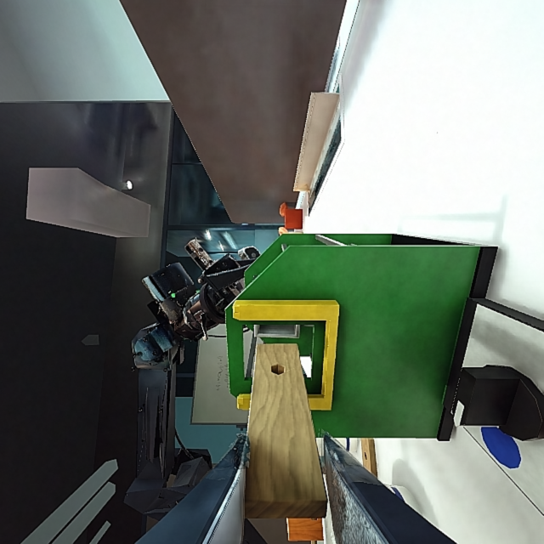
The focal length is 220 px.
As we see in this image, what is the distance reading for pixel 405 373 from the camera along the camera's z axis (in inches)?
5.61

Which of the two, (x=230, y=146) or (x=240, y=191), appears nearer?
(x=230, y=146)

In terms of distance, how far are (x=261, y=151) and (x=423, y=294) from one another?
2.026ft

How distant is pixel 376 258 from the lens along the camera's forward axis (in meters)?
0.12

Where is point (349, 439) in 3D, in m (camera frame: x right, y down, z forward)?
(0.115, 0.247, 0.325)

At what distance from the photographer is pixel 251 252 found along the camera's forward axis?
0.35 m

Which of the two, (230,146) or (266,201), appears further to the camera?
(266,201)

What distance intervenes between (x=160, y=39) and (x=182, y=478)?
2.330ft

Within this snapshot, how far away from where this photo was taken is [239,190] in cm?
83.9

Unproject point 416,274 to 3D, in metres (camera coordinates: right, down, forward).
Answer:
(0.083, 0.001, 0.126)

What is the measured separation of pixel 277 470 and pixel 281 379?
40 millimetres

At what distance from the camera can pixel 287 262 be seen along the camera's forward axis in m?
0.12

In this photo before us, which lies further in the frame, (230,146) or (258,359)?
(230,146)

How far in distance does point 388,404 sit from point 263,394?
0.10 m

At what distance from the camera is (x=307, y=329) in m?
0.24

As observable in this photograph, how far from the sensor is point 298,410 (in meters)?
0.09

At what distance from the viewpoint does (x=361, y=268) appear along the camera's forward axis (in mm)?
126
